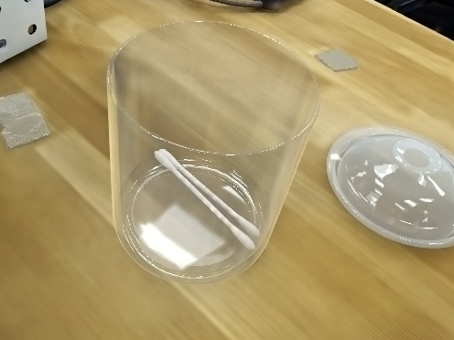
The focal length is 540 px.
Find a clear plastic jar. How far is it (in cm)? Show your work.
Position in the image: (253, 102)
Opposite edges: (213, 21), (213, 283)
Size in pixels = 283 − 21 = 262 px
Real size ≈ 12.3 cm
Depth = focal length × real size / size in pixels = 540 × 12.3 / 262 = 25.4 cm
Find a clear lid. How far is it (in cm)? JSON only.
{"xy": [409, 187], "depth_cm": 29.7}
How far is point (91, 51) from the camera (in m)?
0.39
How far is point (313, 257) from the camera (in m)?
0.28
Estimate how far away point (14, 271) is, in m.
0.25
